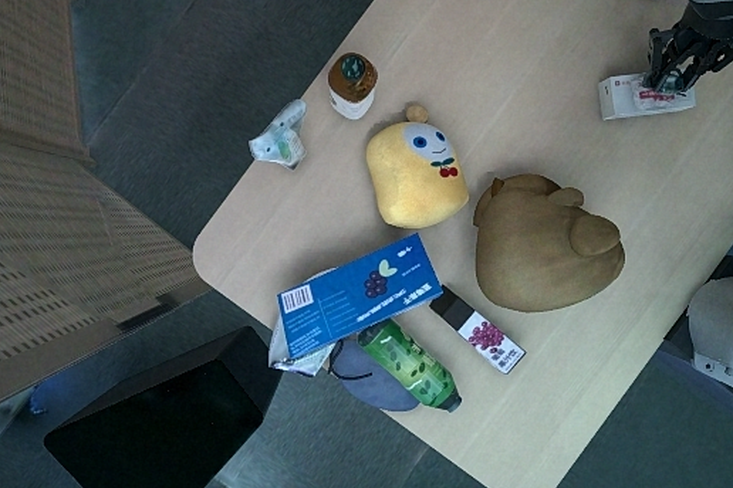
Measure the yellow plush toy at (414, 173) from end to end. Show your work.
Physical span ≈ 16.1 cm
Opposite edges: (398, 123), (432, 225)
Span in pixels = √((432 − 398)² + (225 − 123)²) = 108 px
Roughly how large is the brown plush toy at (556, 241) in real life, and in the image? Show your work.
Physical span ≈ 19.0 cm
Opposite edges: (475, 246), (619, 238)
Span in pixels = √((619 − 475)² + (246 − 238)²) = 144 px
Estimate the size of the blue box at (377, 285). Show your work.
Physical span ≈ 22.6 cm
Opposite edges: (284, 326), (430, 263)
Span in pixels = √((430 − 284)² + (326 − 263)²) = 159 px
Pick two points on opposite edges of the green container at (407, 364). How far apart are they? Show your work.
Physical span ≈ 5.8 cm
Opposite edges: (396, 377), (423, 349)
Span in pixels = √((423 − 396)² + (377 − 349)²) = 39 px
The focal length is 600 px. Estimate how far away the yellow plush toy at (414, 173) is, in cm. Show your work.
Distance = focal length × physical span / span in pixels = 600 × 16.1 / 108 = 89.4 cm
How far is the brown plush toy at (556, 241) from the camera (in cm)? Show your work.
Distance = focal length × physical span / span in pixels = 600 × 19.0 / 144 = 79.2 cm
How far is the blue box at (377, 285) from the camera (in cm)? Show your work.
Distance = focal length × physical span / span in pixels = 600 × 22.6 / 159 = 85.3 cm
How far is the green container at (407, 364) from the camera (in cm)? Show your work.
Distance = focal length × physical span / span in pixels = 600 × 5.8 / 39 = 89.2 cm
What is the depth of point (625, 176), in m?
0.956
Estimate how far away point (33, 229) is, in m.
0.943
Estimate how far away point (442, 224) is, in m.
0.945
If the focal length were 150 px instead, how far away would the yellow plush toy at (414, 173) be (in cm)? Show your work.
Distance = focal length × physical span / span in pixels = 150 × 16.1 / 108 = 22.4 cm
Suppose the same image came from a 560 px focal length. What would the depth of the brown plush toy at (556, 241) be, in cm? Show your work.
Distance = focal length × physical span / span in pixels = 560 × 19.0 / 144 = 73.9 cm
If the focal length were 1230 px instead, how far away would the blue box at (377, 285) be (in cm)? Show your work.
Distance = focal length × physical span / span in pixels = 1230 × 22.6 / 159 = 174.8 cm
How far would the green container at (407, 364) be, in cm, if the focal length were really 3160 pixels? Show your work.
Distance = focal length × physical span / span in pixels = 3160 × 5.8 / 39 = 469.9 cm
